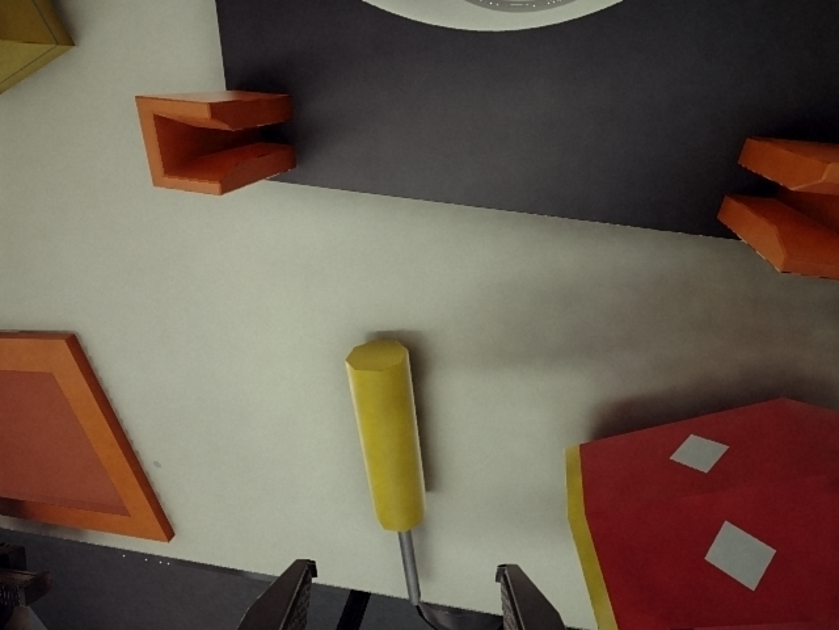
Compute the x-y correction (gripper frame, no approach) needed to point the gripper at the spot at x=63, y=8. To line the gripper up with the spot at x=63, y=8 in its own frame, it should move 90mm left and 107mm up.
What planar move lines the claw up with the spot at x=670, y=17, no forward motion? To aim the arm at the spot at x=670, y=17, jog it 47mm right and 98mm up.
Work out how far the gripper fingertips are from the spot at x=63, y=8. The separation between the fingertips and the spot at x=63, y=8 measures 159mm.
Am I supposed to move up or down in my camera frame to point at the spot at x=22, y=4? Going by the hand-eye camera, the hand must shift toward the spot at x=22, y=4 up.
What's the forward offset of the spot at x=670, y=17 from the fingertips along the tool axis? The gripper's remaining advance to be level with the spot at x=670, y=17 is 33mm.
